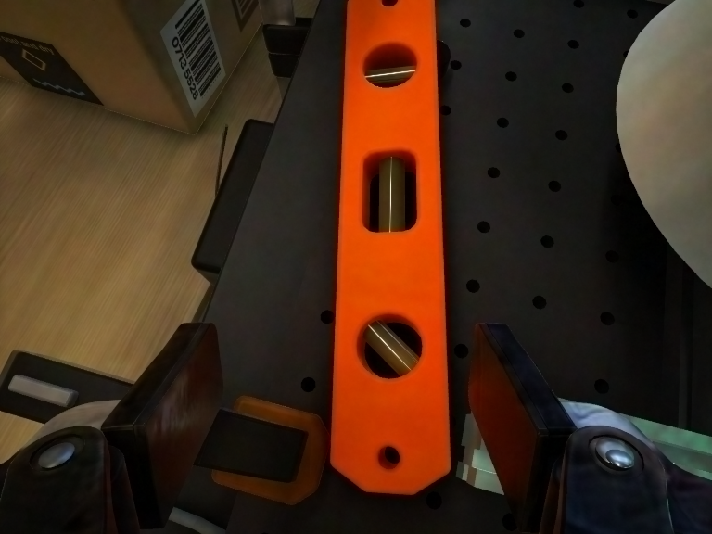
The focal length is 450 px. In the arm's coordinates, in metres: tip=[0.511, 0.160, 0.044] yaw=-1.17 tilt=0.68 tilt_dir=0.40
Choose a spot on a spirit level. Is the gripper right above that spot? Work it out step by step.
Spirit level: at (393, 94)
Spot straight below the gripper: (347, 364)
Offset right in the picture: about 0.017 m
Offset up in the picture: about 0.100 m
Picture right, in the arm's axes = (cos(yaw), sin(yaw)) = (cos(-1.17), sin(-1.17)) = (0.390, -0.921)
Picture up, in the arm's axes = (-sin(yaw), cos(yaw)) = (0.921, 0.390)
Move = offset right * picture right + offset up * picture up = 0.017 * (0.390, -0.921) + 0.100 * (0.921, 0.390) = (0.099, 0.023) m
New position = tip + move = (0.511, 0.160) + (0.099, 0.023) = (0.610, 0.183) m
Distance to move = sqrt(0.099^2 + 0.023^2) = 0.102 m
Lined up (within 0.02 m)? 0.102 >= 0.02, so no
